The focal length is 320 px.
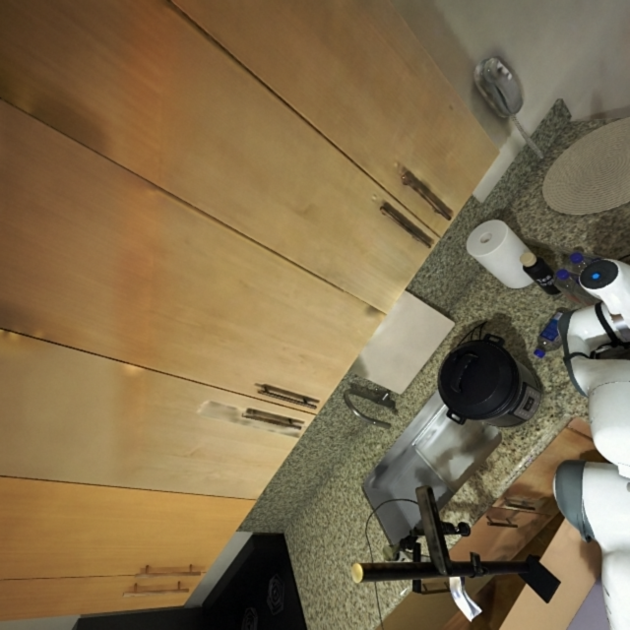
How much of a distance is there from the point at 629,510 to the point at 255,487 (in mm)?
1000

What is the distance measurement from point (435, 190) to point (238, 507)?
4.018 feet

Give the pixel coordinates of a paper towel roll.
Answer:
(497, 255)

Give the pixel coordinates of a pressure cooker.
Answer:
[507,393]

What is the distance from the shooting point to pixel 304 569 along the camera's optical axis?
1.612 meters

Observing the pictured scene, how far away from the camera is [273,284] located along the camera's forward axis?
0.810 m

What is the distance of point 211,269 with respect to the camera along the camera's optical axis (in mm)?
741

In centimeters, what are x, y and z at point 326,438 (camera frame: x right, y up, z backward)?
(5.7, -62.7, -160.7)

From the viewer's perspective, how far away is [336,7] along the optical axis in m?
0.606

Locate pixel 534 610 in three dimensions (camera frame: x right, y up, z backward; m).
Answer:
(0.624, -0.843, -0.902)

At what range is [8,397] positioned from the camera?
71.4 centimetres

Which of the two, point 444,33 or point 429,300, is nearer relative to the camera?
point 444,33

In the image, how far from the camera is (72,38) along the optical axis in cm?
51.0

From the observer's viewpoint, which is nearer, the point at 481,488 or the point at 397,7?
the point at 397,7

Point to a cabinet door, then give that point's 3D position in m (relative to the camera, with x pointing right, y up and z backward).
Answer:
[177,544], at (-0.486, -0.813, -1.119)

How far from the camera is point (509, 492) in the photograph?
1.197m

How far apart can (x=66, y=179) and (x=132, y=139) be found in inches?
5.56

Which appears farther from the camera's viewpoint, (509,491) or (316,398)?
(509,491)

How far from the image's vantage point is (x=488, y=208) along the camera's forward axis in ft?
4.320

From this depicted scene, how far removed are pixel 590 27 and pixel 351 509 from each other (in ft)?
7.126
